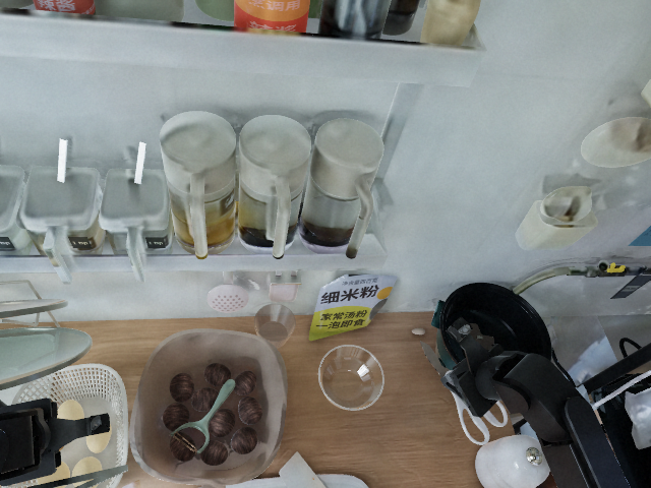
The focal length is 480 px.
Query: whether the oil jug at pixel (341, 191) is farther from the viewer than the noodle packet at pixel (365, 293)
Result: No
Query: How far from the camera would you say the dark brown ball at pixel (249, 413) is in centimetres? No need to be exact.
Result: Approximately 84 cm
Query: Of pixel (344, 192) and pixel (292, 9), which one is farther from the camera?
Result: Pixel (344, 192)
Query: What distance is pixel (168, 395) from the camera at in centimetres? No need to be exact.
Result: Approximately 87 cm
